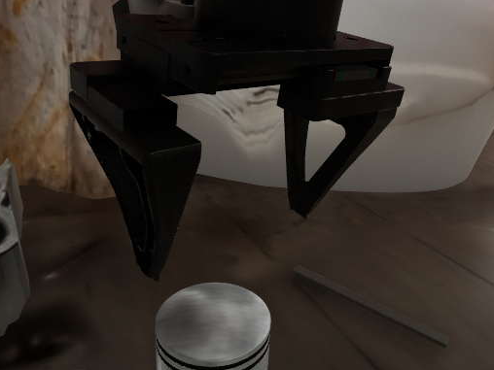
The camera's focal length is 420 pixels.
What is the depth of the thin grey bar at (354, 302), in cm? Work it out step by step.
Actual span ≈ 13.6 cm
Endpoints: (293, 273), (447, 346)
Span in pixels = √((447 - 293)² + (346 - 273)²) = 170 px
Depth = focal length × actual span / span in pixels = 420 × 13.6 / 170 = 33.6 cm
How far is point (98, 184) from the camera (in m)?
0.509
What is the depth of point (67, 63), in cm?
47.7
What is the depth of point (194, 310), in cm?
23.1
